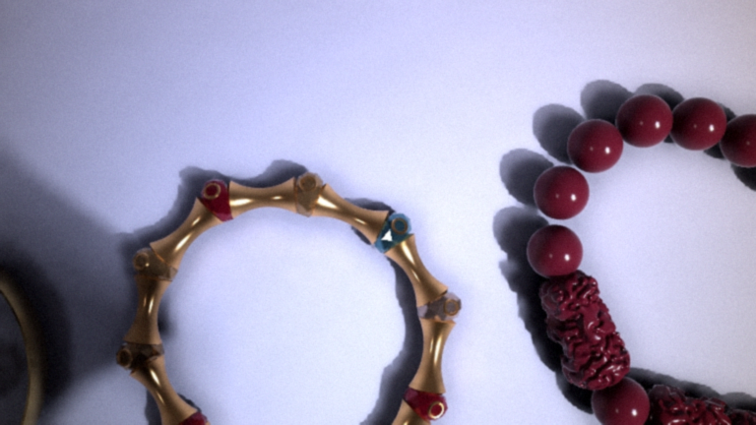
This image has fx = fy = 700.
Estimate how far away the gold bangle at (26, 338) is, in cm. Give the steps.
Real size ≈ 3.0 cm
Edge pixels: (18, 282), (39, 417)
Size in the image = √((39 − 18)² + (417 − 282)²) = 137 px
Distance from the camera = focal length × real size ÷ size in the image = 700 × 3.0 ÷ 137 = 15.3 cm
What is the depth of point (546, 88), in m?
0.16
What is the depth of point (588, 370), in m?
0.15
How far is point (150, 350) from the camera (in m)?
0.15
